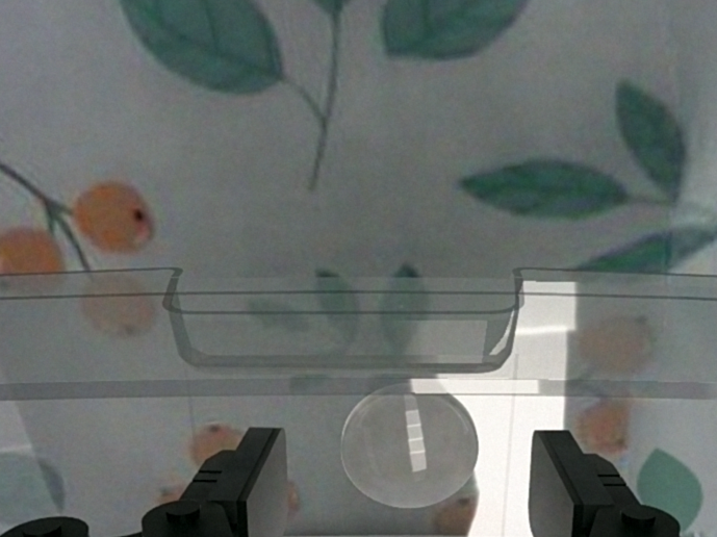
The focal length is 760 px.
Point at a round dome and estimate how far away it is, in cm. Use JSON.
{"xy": [432, 443], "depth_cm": 16.4}
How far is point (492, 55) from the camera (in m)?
0.205
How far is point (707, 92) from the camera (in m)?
0.210
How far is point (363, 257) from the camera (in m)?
0.229
